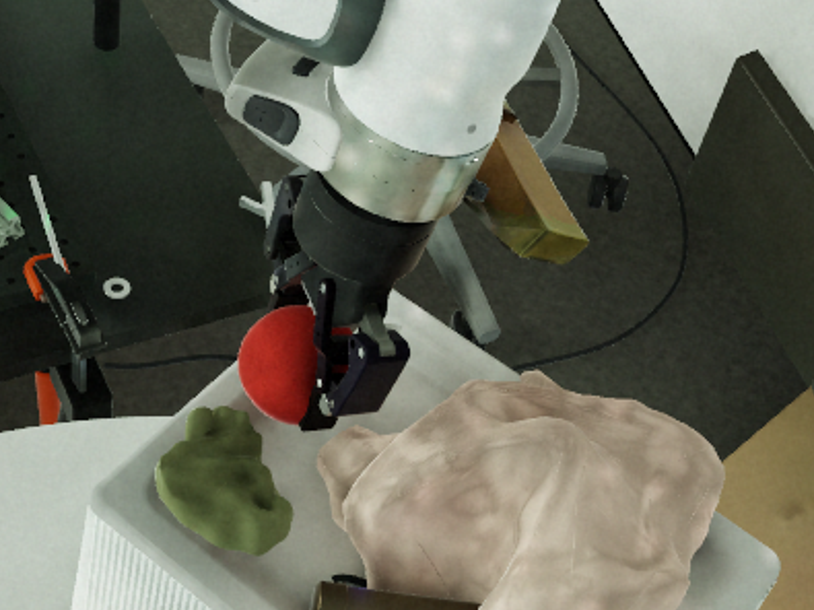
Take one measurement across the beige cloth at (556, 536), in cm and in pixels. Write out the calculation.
Real size ≈ 22.6 cm
Edge pixels: (319, 453), (690, 583)
Size in pixels = √((690 - 319)² + (583 - 453)²) = 393 px
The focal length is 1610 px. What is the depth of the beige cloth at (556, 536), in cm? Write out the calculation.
Depth = focal length · real size / size in pixels = 1610 · 22.6 / 393 = 92.6 cm
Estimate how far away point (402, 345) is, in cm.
86.5
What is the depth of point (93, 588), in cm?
97.8
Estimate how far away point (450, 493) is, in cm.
90.1
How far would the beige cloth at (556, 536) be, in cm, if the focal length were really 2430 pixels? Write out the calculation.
Depth = focal length · real size / size in pixels = 2430 · 22.6 / 393 = 139.7 cm
